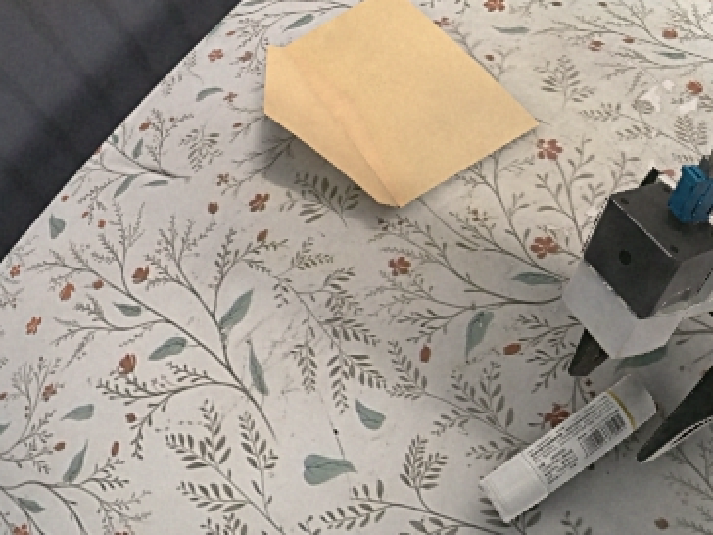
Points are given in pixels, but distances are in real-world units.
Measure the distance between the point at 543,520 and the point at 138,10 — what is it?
1.881 ft

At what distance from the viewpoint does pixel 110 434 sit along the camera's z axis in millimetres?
441

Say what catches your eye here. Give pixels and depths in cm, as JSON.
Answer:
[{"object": "yellow envelope", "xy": [361, 98], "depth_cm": 51.7}, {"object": "white glue stick", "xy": [545, 459], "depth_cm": 31.7}]

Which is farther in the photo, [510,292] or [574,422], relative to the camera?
[510,292]

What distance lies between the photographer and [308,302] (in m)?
0.443

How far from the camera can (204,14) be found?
2.276 feet

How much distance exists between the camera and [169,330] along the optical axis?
1.541 ft

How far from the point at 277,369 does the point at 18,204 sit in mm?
376

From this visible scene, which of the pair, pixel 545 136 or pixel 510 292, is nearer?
pixel 510 292

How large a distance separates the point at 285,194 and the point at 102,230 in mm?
167

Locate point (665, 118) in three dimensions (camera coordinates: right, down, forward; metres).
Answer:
(0.204, -0.101, 0.425)

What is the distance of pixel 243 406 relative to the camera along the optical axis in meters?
0.418

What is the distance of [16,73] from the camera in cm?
56.3

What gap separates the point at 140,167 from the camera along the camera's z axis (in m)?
0.573

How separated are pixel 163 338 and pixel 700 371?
0.343 meters

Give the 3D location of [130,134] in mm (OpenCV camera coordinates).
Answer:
(-204, -124, 604)

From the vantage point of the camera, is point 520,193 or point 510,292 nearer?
point 510,292

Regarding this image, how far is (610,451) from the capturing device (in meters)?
0.333
